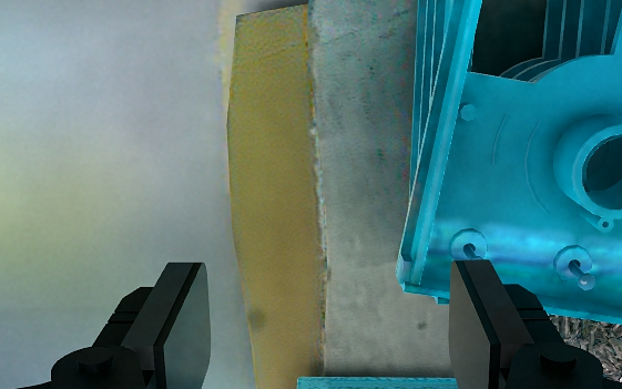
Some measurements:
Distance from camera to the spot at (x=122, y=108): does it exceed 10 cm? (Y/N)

Y

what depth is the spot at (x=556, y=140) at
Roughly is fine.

22 cm

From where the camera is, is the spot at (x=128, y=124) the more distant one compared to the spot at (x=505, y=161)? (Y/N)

Y

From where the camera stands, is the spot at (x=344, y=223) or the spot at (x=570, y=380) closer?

the spot at (x=570, y=380)

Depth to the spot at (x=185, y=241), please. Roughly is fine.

32 cm

